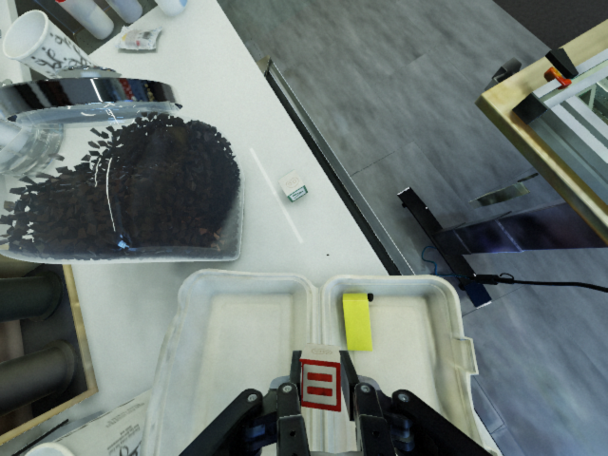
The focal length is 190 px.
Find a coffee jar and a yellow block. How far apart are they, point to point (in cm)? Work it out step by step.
Coffee jar: pixel (122, 181), depth ≈ 13.3 cm
Yellow block: pixel (360, 323), depth ≈ 23.0 cm
Offset in the image plane ≈ 23.9 cm
Depth offset = 23.0 - 13.3 = 9.7 cm
Straight-line distance = √(offset in the image plane² + depth offset²) = √(23.9² + 9.7²) = 25.8 cm
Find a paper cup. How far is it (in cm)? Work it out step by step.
Pixel: (31, 33)
Opposite edges: (32, 69), (65, 34)
Size in pixels = √((65 - 32)² + (69 - 34)²) = 48 px
Physical size ≈ 7.6 cm
Distance = focal length × physical size / size in pixels = 190 × 7.6 / 48 = 30.1 cm
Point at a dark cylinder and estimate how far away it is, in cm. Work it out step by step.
Pixel: (53, 369)
Opposite edges: (27, 354), (42, 397)
Size in pixels = √((42 - 27)² + (397 - 354)²) = 46 px
Physical size ≈ 6.6 cm
Distance = focal length × physical size / size in pixels = 190 × 6.6 / 46 = 27.3 cm
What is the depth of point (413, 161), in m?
1.132
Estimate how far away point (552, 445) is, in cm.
83.2
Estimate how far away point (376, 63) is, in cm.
127.8
